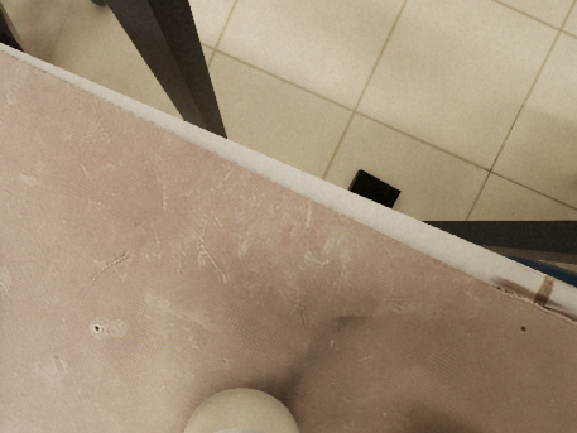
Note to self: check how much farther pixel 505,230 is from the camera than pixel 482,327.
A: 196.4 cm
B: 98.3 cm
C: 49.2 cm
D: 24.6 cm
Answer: C: 49.2 cm
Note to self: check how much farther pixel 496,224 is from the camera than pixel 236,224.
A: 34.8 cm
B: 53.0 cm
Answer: B: 53.0 cm
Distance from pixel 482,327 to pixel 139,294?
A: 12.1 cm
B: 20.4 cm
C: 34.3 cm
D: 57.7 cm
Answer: A: 12.1 cm
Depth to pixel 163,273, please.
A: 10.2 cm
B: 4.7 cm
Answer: A: 10.2 cm
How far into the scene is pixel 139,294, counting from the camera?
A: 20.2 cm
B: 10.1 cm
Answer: B: 10.1 cm
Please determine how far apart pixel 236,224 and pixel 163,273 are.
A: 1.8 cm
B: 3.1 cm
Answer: B: 3.1 cm
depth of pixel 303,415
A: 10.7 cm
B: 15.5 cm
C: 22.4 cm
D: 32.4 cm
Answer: A: 10.7 cm
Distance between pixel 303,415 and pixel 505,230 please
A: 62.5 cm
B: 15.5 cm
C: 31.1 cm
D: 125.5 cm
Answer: A: 62.5 cm
